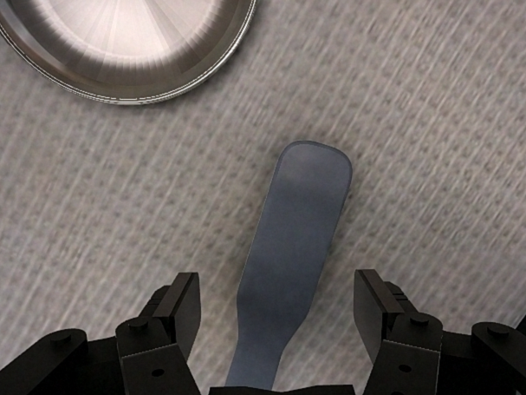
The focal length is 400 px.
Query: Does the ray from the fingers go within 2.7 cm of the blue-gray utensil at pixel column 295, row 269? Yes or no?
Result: Yes.
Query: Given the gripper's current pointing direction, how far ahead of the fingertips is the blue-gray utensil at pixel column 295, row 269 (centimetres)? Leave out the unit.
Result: 5.2
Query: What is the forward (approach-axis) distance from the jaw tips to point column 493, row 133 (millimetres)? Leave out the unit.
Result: 87
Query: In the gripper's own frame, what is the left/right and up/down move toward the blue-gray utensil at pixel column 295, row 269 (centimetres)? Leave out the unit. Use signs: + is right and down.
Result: (1.0, 1.0)
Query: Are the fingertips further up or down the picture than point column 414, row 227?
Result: Down.
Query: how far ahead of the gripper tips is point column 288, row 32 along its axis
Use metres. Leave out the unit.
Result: 0.086
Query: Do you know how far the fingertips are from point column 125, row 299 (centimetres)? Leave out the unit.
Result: 12.7
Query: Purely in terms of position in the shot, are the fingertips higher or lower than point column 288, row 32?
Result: Lower.
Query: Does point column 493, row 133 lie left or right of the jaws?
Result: right
